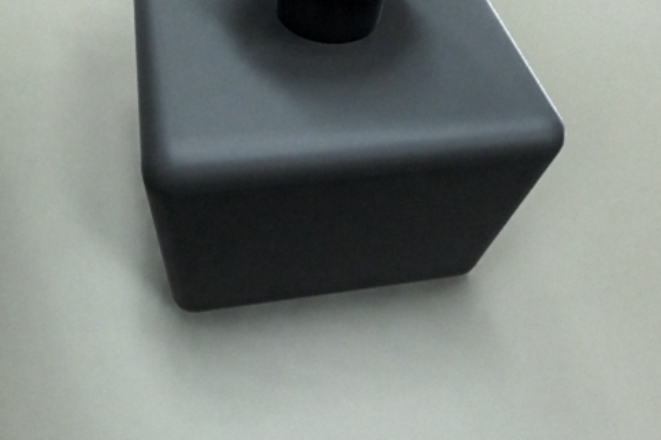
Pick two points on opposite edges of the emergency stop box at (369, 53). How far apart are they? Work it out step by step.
Real span ≈ 7.6 cm
Edge pixels: (136, 85), (509, 34)
Span in the image = √((509 − 136)² + (85 − 34)²) = 376 px
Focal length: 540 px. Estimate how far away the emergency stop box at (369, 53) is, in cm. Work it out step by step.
Distance = focal length × real span / span in the image = 540 × 7.6 / 376 = 10.9 cm
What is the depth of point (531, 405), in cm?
12.9
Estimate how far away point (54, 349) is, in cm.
12.8
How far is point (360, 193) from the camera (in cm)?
10.0
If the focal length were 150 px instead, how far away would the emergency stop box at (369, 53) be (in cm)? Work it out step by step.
Distance = focal length × real span / span in the image = 150 × 7.6 / 376 = 3.0 cm
